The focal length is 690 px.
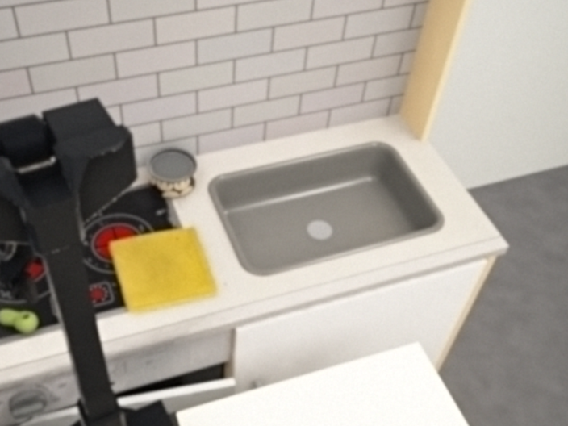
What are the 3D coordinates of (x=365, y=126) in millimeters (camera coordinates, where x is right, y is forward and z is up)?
(123, 1048, 130)

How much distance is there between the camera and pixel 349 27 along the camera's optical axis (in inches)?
35.98

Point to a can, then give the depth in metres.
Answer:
(163, 175), 0.897 metres

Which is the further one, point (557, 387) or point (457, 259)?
point (557, 387)

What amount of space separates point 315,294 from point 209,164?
0.848 feet

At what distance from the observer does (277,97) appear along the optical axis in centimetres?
95.3

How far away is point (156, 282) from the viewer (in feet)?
2.651

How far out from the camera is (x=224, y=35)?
0.848 meters

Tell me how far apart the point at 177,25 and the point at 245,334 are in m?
0.375

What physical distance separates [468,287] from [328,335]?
20.6 cm

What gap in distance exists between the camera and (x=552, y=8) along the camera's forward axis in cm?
163.9

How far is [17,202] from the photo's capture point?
33.8 cm

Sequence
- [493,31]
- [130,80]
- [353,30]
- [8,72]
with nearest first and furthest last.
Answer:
[8,72], [130,80], [353,30], [493,31]

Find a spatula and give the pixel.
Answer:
(3, 315)

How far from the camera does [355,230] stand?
980 mm

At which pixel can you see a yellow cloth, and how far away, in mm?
[164, 276], 815 mm

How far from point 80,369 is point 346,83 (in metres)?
0.657

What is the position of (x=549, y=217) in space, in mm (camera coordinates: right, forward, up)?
(751, 2000, -14)

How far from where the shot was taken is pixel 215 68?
2.879 feet

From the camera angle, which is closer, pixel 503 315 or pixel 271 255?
pixel 271 255
